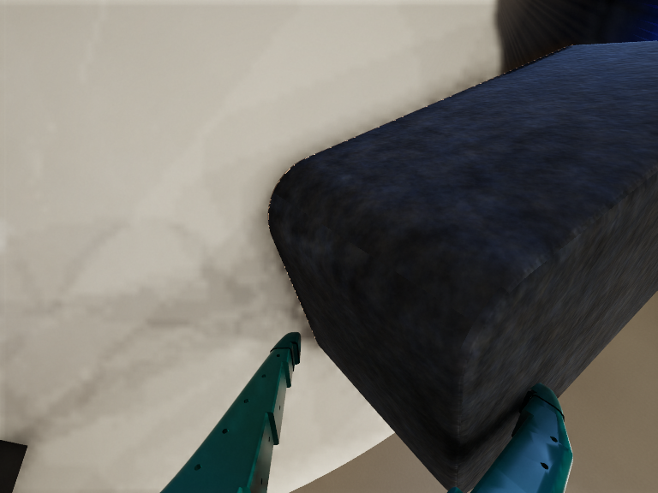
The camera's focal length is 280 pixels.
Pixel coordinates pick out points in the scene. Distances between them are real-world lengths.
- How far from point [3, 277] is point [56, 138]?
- about 4.8 cm
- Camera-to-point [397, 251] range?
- about 7.0 cm
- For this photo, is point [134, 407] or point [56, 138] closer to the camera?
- point [56, 138]
